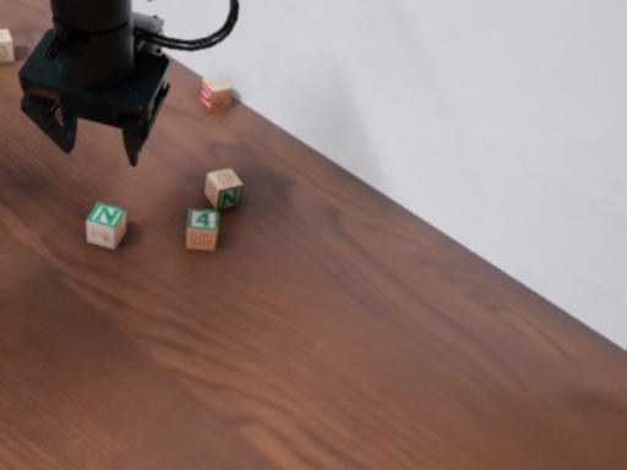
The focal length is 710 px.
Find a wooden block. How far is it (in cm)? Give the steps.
Pixel: (212, 88)
Endpoints: (199, 96), (232, 89)
Size in the image = sqrt((232 - 199)**2 + (96 - 89)**2) = 34 px
Real size ~ 4.4 cm
Depth = focal length * real size / size in the image = 710 * 4.4 / 34 = 91.9 cm
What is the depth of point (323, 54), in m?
0.81
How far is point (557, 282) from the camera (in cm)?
75.5
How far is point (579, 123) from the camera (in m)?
0.66
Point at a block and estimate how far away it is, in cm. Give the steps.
Pixel: (107, 225)
Endpoints: (100, 245), (111, 205)
Size in the image = sqrt((111 - 100)**2 + (245 - 205)**2) = 41 px
Real size ~ 4.1 cm
Depth = focal length * real size / size in the image = 710 * 4.1 / 41 = 71.0 cm
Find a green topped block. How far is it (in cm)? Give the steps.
Pixel: (203, 225)
Endpoints: (200, 249), (204, 209)
Size in the image = sqrt((204 - 200)**2 + (249 - 209)**2) = 40 px
Real size ~ 4.1 cm
Depth = focal length * real size / size in the image = 710 * 4.1 / 40 = 72.8 cm
